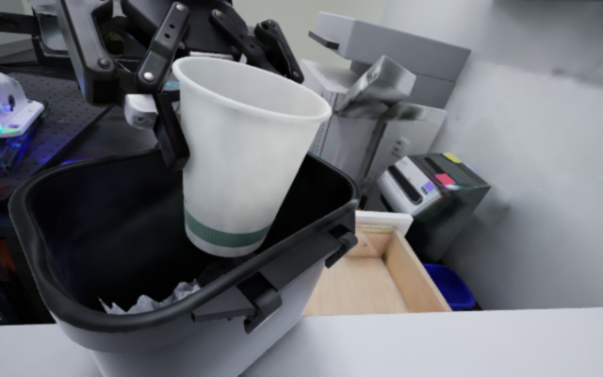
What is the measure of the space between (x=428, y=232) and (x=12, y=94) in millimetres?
1395

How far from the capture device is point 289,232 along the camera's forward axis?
283 millimetres

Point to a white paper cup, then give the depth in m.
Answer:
[223, 133], 0.127 m

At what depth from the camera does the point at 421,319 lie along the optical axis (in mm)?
324

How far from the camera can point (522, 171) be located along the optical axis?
1.20 metres

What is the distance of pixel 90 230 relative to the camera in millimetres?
184

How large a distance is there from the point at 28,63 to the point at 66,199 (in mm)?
1150

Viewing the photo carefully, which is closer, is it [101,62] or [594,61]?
[101,62]

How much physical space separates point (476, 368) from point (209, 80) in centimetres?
37.1

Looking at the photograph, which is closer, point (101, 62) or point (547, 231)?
point (101, 62)

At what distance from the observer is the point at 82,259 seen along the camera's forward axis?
0.608ft

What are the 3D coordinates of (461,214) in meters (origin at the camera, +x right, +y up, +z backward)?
(0.707, -0.115, -1.213)

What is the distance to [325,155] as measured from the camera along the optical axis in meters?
1.63

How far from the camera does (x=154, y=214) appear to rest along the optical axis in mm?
215

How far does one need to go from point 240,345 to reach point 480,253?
1.52 m

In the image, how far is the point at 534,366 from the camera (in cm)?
30.5

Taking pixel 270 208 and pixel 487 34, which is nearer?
pixel 270 208

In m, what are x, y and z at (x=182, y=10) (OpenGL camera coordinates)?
(-0.072, 0.107, -0.165)
